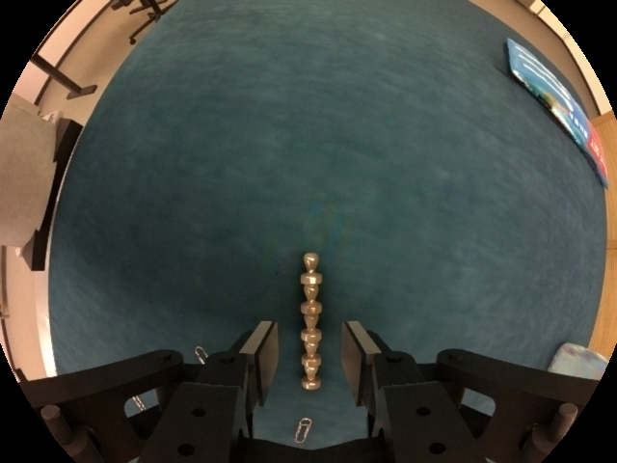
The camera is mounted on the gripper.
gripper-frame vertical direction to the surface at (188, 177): up
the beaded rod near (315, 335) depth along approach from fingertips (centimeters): 2.0
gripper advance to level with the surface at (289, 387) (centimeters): 3.1
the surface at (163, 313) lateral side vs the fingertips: left
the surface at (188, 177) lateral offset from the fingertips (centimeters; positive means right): -7.8
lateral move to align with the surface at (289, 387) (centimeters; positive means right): -1.2
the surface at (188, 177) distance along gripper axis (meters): 0.032
